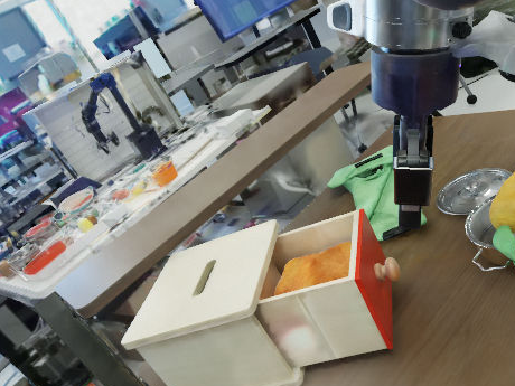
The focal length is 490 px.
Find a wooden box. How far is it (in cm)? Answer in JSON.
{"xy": [230, 318], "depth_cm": 43.9}
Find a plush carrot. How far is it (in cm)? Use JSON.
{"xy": [509, 201], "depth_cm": 47.1}
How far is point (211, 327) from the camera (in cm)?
44.8
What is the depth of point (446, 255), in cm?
54.2
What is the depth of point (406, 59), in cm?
38.4
